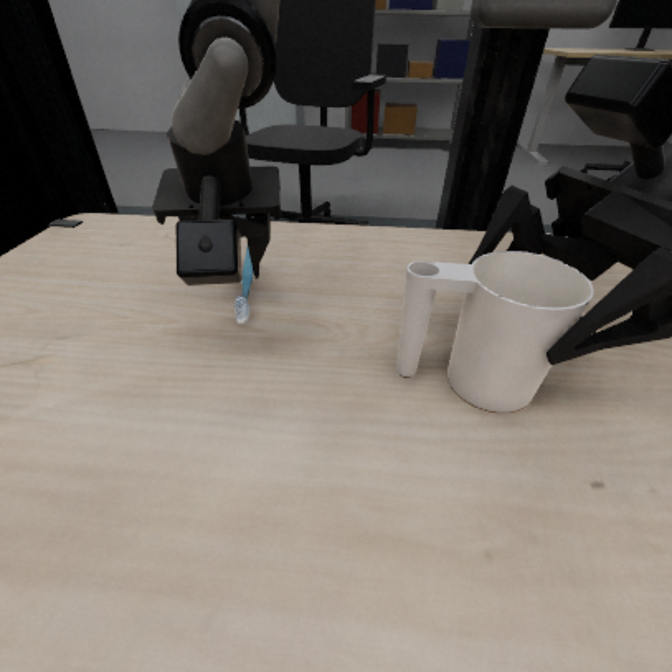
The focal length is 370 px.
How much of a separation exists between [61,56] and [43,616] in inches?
83.44

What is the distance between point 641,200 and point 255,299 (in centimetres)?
32.0

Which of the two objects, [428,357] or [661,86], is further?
[428,357]

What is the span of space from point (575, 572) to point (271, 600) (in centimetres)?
16.1

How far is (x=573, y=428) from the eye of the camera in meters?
0.266

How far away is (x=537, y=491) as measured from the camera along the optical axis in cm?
22.7

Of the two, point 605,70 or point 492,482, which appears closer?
point 605,70

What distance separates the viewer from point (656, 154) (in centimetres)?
21.7

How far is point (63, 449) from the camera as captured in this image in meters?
0.250

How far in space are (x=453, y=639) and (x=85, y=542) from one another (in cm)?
20.0

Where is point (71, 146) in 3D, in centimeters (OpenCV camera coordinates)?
(-89.6, -63.4, 130.4)

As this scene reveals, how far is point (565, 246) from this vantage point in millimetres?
285

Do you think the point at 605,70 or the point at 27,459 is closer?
the point at 605,70

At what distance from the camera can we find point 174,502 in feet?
0.726

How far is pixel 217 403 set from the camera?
11.14 inches

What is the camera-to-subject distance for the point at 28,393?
11.43 inches

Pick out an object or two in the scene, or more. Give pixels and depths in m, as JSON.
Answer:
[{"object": "white cup", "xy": [501, 299], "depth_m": 0.223}]

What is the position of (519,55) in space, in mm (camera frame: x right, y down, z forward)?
(295, -444, 615)
